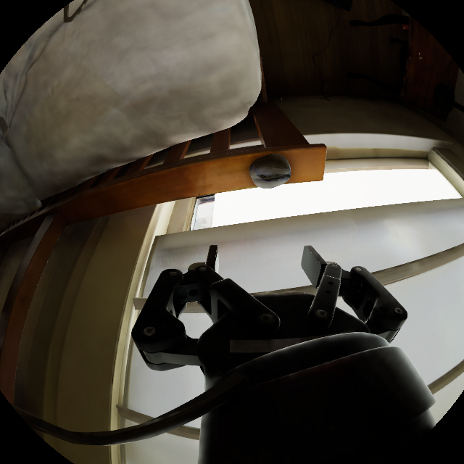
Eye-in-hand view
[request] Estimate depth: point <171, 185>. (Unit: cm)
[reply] 30.1 centimetres
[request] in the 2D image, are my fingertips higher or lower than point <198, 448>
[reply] higher
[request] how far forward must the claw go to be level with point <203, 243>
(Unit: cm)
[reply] 14.6 centimetres
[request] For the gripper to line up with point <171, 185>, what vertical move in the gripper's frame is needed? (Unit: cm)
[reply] 4.3 centimetres up
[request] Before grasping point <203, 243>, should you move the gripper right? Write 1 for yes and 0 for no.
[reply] 0
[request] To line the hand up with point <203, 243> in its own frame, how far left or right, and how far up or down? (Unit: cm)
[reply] 7.5 centimetres left, then 5.7 centimetres down
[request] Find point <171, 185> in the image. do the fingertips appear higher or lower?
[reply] lower
